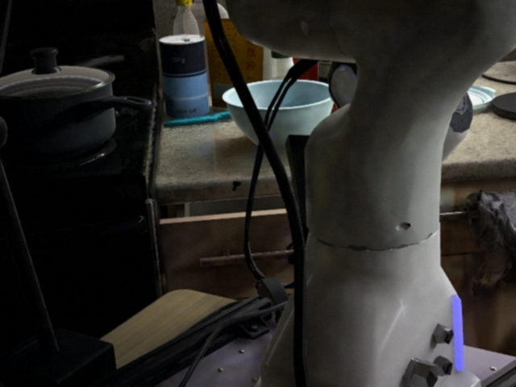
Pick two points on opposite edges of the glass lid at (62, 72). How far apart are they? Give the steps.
Physical size ≈ 14.8 cm
Edges: (4, 75), (107, 70)
Size in pixels = √((107 − 4)² + (75 − 70)²) = 103 px
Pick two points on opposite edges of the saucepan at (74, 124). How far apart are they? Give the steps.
Physical size ≈ 8.0 cm
Edges: (70, 96), (79, 150)
Size in pixels = √((79 − 70)² + (150 − 96)²) = 55 px
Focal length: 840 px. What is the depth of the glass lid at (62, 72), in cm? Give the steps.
Depth = focal length × physical size ÷ size in pixels = 840 × 14.8 ÷ 103 = 120.7 cm
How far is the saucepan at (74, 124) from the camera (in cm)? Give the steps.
Depth = focal length × physical size ÷ size in pixels = 840 × 8.0 ÷ 55 = 122.2 cm
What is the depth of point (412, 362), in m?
0.655
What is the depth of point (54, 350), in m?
0.815
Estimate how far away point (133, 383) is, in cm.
79.3
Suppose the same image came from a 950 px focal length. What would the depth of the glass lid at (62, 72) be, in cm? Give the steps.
Depth = focal length × physical size ÷ size in pixels = 950 × 14.8 ÷ 103 = 136.5 cm
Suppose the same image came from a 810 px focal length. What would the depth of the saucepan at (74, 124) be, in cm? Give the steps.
Depth = focal length × physical size ÷ size in pixels = 810 × 8.0 ÷ 55 = 117.8 cm
